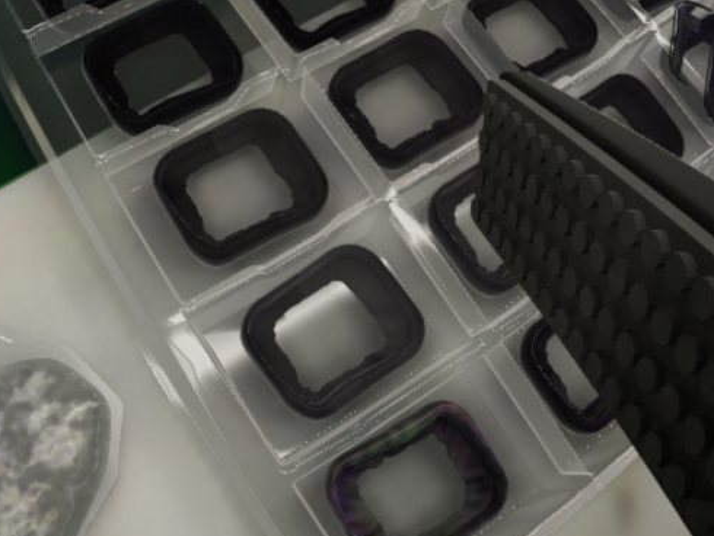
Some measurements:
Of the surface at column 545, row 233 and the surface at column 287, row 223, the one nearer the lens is the surface at column 545, row 233.
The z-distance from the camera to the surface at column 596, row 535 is 10 inches.
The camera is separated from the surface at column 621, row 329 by 3 inches.
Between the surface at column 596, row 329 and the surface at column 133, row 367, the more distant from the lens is the surface at column 133, row 367.
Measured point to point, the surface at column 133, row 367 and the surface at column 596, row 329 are 8 inches apart.
